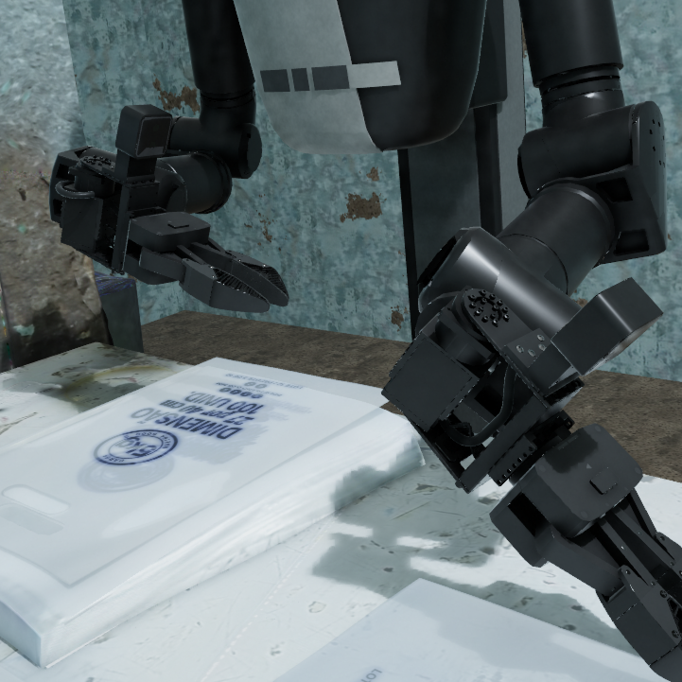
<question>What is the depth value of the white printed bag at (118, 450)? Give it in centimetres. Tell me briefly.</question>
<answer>93.6cm.</answer>
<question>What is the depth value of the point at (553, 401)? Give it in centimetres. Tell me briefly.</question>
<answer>58.5cm.</answer>
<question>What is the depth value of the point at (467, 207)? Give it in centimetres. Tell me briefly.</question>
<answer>126.4cm.</answer>
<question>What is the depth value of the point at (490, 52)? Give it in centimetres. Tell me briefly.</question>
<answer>116.2cm.</answer>
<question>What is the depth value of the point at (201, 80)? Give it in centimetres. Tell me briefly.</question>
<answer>131.5cm.</answer>
